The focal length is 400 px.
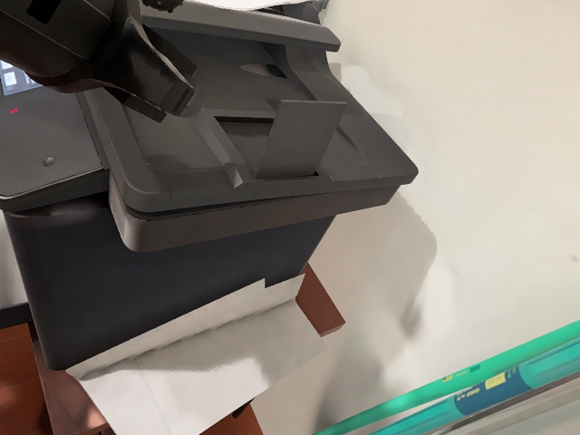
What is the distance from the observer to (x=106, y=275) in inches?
17.89

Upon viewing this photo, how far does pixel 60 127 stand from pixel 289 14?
34.7cm

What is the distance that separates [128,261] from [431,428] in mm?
406

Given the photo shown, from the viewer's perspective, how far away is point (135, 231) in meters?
0.336

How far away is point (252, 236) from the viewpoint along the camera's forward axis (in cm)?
54.8

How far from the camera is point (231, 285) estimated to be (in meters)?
0.627

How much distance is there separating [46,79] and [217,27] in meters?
0.219

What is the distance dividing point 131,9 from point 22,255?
29.3cm

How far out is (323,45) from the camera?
17.64 inches

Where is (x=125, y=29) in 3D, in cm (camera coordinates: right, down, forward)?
(-7.6, -8.6, 18.3)

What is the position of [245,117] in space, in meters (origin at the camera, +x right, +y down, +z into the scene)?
(-0.049, -0.109, 0.431)

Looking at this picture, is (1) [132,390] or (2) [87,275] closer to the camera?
(2) [87,275]

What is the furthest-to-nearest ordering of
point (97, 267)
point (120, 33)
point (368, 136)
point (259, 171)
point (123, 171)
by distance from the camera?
point (368, 136), point (97, 267), point (259, 171), point (123, 171), point (120, 33)

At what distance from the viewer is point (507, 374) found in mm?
395

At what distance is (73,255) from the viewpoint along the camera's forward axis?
40.3cm

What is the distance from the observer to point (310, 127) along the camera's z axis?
347 mm

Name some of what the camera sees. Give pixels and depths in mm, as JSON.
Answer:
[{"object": "teal broom handle", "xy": [470, 401], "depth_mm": 424}]

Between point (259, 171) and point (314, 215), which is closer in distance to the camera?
point (259, 171)
